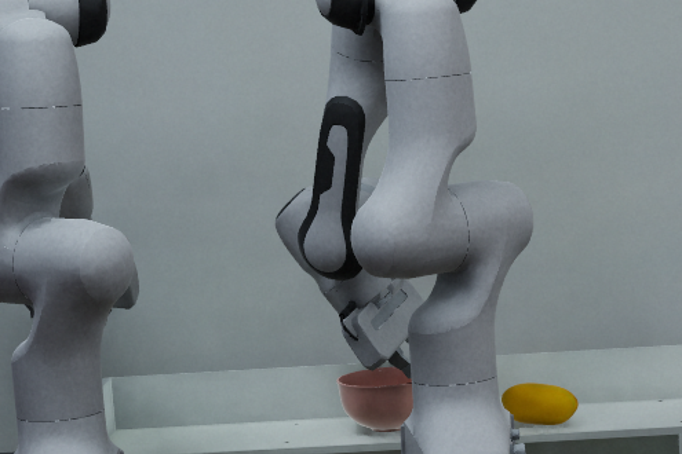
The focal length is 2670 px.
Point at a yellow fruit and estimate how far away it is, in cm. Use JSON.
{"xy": [538, 402], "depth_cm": 375.6}
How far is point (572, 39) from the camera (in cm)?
389.1
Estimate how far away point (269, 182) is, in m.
3.943
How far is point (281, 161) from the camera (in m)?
3.938
